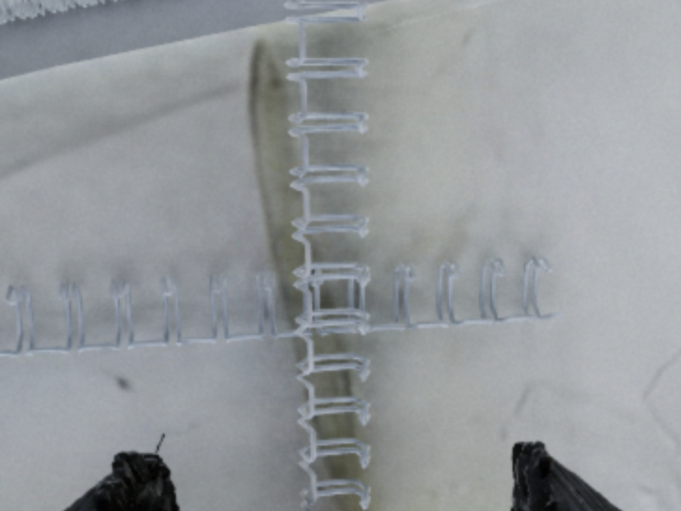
Q: For this image, is the spot at [115, 431] less than 19 centimeters away from the camera? True or false?
A: true
Q: distance from camera to the spot at [565, 45]?
A: 14.1 centimeters
Q: Depth estimate for the spot at [408, 128], please.
A: 13.9 centimeters
Q: Tell me the distance from the camera to the spot at [257, 508].
A: 15.4 centimeters
Q: How far into the scene is the spot at [521, 347], counting from the camera?
A: 15.4 centimeters
Q: the depth at the spot at [289, 412]?
A: 15.0 centimeters
Q: Does the spot at [431, 148] sit beyond the 10 centimeters mark from the camera? True or false?
A: true
